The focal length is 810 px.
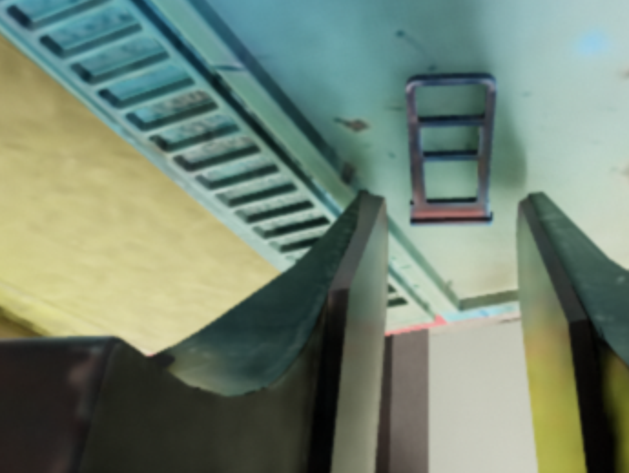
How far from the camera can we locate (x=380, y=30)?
4.72 inches

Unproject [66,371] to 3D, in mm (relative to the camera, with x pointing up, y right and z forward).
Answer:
(-6, -11, 37)

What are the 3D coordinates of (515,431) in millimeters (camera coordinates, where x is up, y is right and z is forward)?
(-354, 363, 1452)

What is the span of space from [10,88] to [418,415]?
0.365m

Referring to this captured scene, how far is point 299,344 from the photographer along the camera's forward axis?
0.085 metres

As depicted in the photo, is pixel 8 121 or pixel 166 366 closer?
pixel 166 366

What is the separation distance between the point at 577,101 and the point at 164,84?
0.067 metres

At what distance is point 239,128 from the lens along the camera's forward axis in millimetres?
141

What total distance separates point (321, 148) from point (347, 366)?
0.055 metres

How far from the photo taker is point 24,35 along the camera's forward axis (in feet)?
0.410

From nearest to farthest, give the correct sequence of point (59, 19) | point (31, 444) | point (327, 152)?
point (31, 444) → point (59, 19) → point (327, 152)

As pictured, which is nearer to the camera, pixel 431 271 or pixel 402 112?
pixel 402 112

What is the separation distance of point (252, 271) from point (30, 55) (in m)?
0.080

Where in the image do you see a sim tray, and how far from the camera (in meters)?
[454,210], 0.157 meters

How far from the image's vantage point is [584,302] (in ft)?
0.297

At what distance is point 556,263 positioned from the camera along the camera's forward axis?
104 millimetres

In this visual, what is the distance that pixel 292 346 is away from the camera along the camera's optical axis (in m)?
0.085

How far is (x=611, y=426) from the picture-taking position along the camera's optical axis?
8.0 cm
